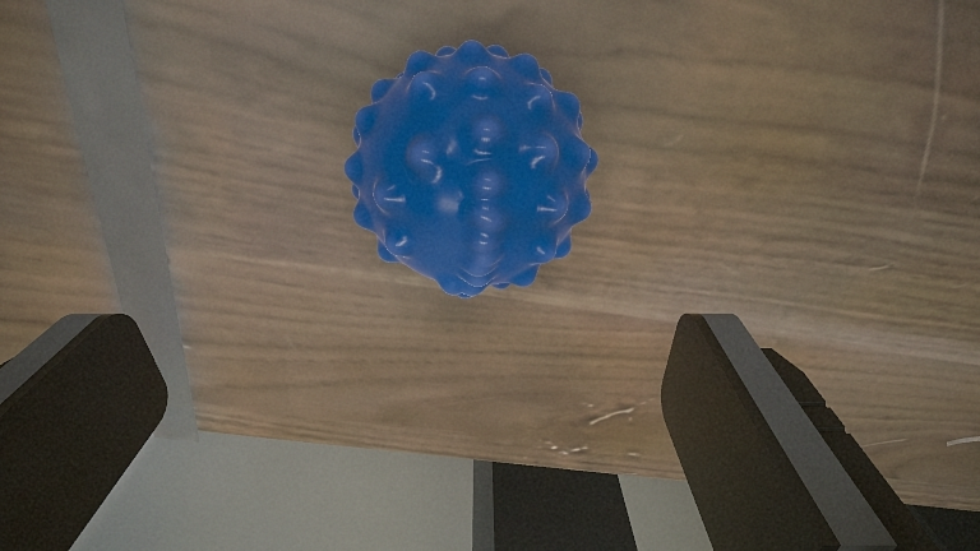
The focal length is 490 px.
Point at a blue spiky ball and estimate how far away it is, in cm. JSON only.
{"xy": [452, 160], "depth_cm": 9.7}
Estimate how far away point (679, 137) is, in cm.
15.4
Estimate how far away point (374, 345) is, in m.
0.197
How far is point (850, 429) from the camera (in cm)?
23.1
